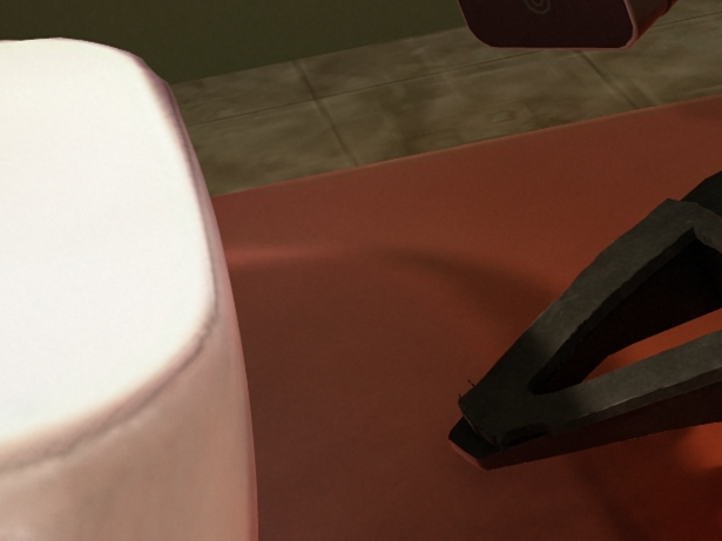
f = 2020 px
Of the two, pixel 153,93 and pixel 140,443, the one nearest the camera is pixel 140,443.
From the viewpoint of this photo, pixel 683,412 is 0.315 meters away.
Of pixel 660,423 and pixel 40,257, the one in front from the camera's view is pixel 40,257.
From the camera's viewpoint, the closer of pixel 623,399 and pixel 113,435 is pixel 113,435.
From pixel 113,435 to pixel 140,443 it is 0.003 meters.
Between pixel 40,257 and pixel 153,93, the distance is 0.054 meters.
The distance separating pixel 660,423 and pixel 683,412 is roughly 0.004 meters.
